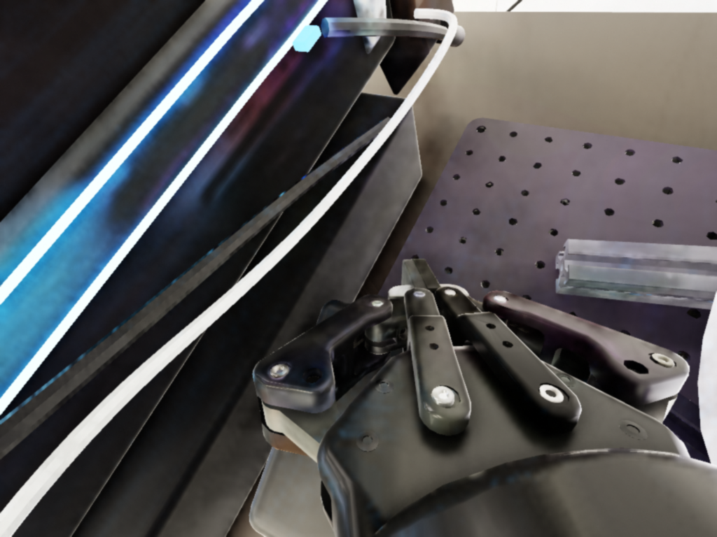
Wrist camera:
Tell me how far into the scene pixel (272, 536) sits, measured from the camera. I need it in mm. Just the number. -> 134
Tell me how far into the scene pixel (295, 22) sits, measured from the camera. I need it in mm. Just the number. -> 135
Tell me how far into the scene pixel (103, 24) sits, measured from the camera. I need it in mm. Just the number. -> 96
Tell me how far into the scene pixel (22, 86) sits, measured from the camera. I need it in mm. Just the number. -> 86
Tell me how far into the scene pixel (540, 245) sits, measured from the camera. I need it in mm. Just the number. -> 202
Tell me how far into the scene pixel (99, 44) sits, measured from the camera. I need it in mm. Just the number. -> 98
